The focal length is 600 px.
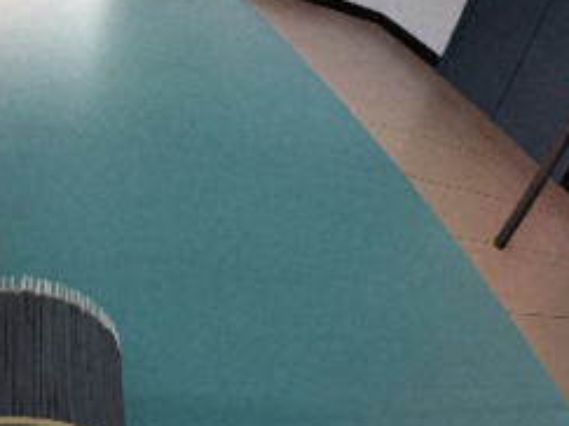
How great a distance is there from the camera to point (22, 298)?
0.136 m

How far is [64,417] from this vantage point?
0.116m

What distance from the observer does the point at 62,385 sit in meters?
0.123

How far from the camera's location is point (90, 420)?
0.122 m
